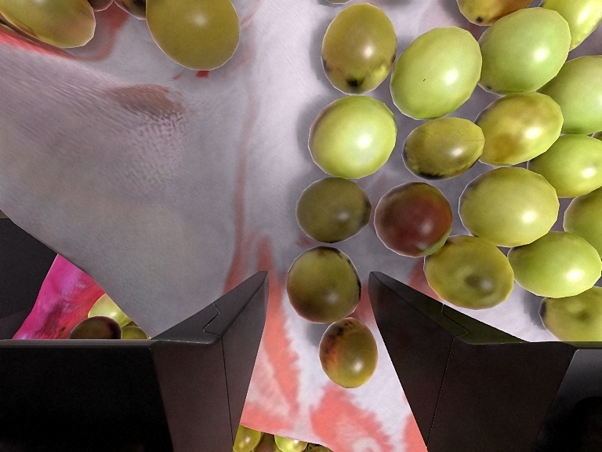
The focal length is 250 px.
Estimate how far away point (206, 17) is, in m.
0.087
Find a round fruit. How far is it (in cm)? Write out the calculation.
Pixel: (320, 270)
Endpoints: (312, 247), (333, 322)
Apparent span = sqrt((333 - 312)**2 + (322 - 247)**2) = 78 px
Physical span ~ 3.1 cm
Distance from the camera = focal length * physical span / apparent span = 250 * 3.1 / 78 = 9.9 cm
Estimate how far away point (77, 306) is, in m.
0.171
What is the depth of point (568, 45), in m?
0.094
